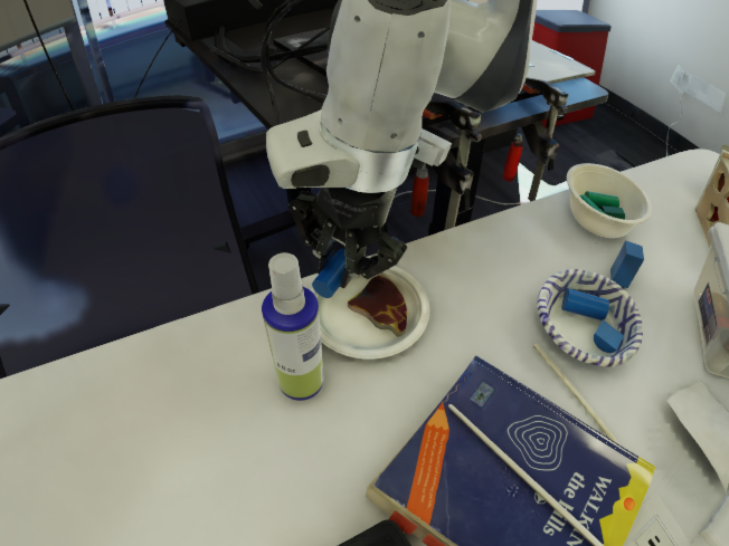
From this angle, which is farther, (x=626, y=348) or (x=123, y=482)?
(x=626, y=348)

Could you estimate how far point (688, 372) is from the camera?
1.678ft

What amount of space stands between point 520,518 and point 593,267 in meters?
0.41

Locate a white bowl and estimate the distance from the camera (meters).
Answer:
(608, 182), 0.723 meters

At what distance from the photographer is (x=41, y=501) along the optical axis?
36.7cm

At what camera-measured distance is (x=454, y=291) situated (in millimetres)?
598

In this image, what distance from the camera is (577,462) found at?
1.301 ft

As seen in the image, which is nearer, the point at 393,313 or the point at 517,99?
the point at 393,313

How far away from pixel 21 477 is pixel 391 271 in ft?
1.74

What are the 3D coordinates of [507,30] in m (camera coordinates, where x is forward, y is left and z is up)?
(0.341, -0.127, 0.202)

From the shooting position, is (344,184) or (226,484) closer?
(344,184)

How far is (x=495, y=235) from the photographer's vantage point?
2.222ft

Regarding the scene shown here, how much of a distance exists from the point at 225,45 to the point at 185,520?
89.6cm

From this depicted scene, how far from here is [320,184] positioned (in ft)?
1.24

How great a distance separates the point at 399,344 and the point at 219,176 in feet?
1.28

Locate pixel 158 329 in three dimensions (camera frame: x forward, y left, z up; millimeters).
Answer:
(540, 261, -74)

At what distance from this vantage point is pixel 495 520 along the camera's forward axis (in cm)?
35.9

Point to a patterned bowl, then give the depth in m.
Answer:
(630, 323), 0.532 m

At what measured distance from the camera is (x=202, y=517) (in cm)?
38.6
